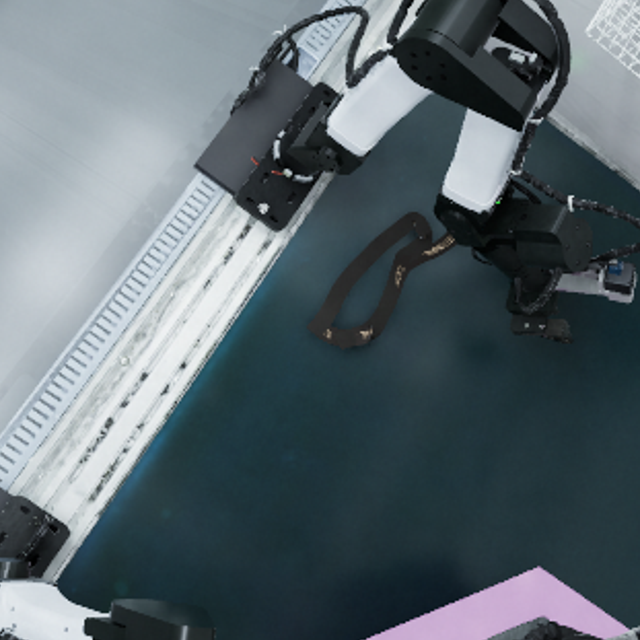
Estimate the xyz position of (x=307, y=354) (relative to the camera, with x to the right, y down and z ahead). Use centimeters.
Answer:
(-1.5, 3.9, 106.9)

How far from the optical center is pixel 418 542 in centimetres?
107.9

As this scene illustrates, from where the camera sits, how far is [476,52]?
0.713m

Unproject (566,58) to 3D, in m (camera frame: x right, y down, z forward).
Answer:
(0.207, -0.219, 0.736)

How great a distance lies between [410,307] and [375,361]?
83 mm

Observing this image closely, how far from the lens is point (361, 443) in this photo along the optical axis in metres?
1.074

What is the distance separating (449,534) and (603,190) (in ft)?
1.703

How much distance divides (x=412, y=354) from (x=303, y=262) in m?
0.176

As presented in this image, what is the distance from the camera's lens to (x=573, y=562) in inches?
44.88

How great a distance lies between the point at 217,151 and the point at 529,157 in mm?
440

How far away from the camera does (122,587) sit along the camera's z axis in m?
0.965

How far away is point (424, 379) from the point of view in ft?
3.653

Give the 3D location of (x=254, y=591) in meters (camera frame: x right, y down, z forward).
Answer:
(-0.072, 0.292, 1.009)

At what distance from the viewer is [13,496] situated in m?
0.935

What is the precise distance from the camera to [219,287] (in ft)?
3.446

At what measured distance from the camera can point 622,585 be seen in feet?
3.797

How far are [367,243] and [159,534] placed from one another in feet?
1.370

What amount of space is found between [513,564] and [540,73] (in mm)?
615
